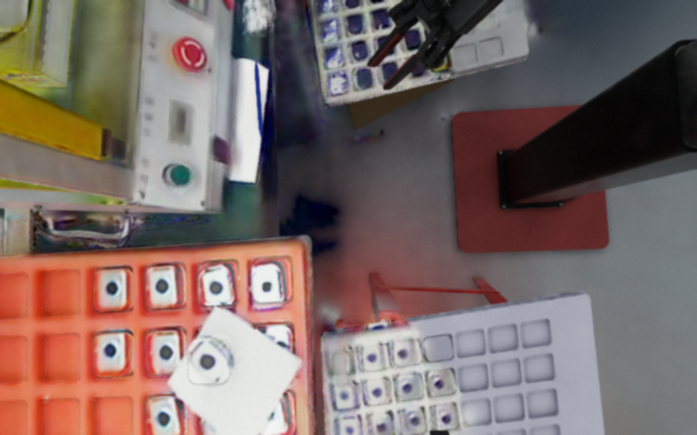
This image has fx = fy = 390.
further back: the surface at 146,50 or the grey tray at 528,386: grey tray at 528,386
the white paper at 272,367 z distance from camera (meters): 0.49
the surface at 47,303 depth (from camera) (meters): 0.52
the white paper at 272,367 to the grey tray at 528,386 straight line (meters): 0.49
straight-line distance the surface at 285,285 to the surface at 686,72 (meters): 0.61
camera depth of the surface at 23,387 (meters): 0.50
